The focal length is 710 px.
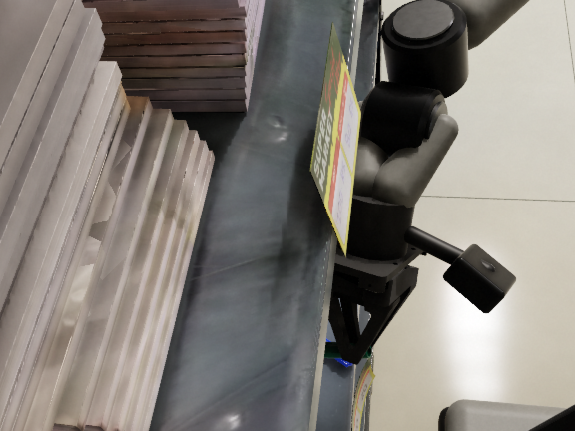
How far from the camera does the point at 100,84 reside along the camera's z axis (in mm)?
303

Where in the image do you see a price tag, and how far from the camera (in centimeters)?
[367,376], 75.1 centimeters

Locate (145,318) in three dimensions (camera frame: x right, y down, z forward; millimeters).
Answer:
(-62, 45, 305)

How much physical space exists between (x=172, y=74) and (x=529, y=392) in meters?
1.400

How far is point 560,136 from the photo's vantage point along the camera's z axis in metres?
1.926

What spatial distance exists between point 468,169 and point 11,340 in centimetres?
176.3

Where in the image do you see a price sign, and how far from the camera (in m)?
(332, 105), 0.358 m

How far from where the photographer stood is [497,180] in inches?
73.64

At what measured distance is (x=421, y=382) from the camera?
5.246ft

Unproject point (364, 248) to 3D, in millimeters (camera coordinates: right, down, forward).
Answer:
(58, 25, 540)

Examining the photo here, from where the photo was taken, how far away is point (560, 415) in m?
0.148

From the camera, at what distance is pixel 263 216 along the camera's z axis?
0.357 m

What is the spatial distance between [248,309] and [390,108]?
0.259 meters

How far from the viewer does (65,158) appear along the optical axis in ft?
0.925

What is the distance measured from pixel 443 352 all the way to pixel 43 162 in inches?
58.47

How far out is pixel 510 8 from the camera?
22.56 inches

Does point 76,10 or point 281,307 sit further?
point 281,307

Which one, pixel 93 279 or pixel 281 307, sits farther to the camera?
pixel 281 307

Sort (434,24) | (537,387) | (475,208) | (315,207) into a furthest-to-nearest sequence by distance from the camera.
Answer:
1. (475,208)
2. (537,387)
3. (434,24)
4. (315,207)
